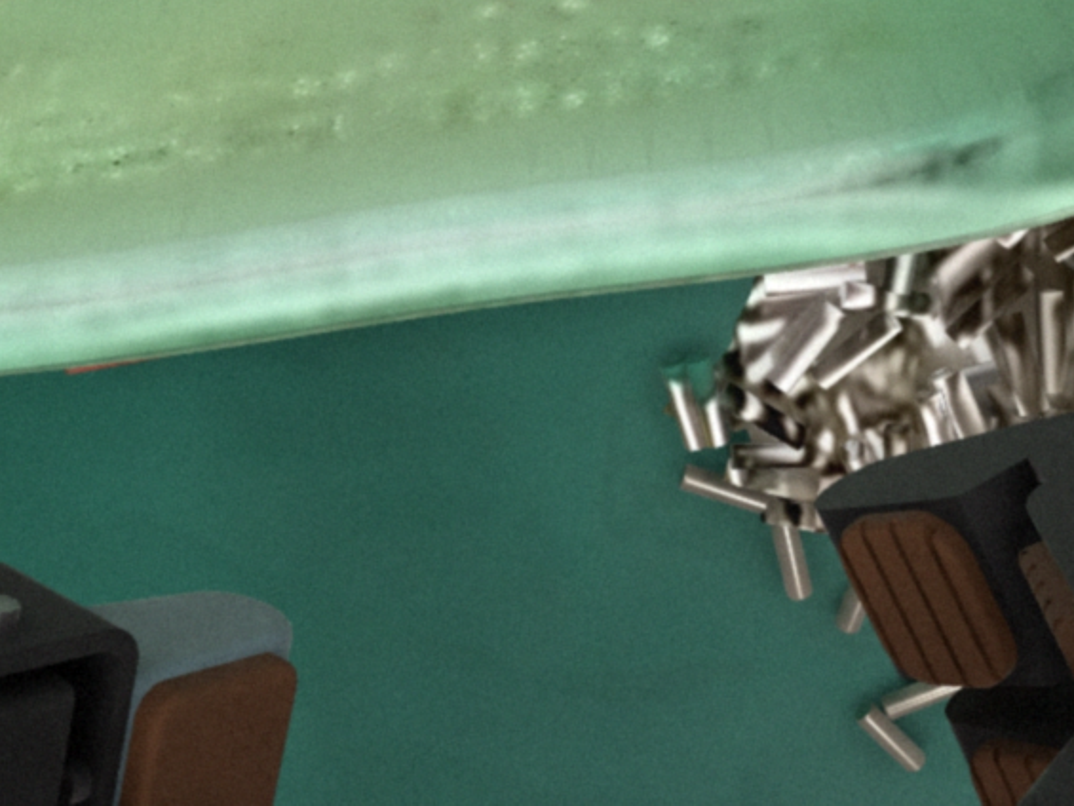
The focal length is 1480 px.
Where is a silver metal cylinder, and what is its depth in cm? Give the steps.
Location: (709, 489)
Edges: (680, 475), (767, 502)
Size in pixels = √((767 − 680)² + (502 − 475)²) = 91 px
Physical size ≈ 1.7 cm
Distance from the camera = focal length × physical size / size in pixels = 1480 × 1.7 / 91 = 27.6 cm
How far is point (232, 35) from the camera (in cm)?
22.0
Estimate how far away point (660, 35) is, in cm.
20.4
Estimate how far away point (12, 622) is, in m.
0.119
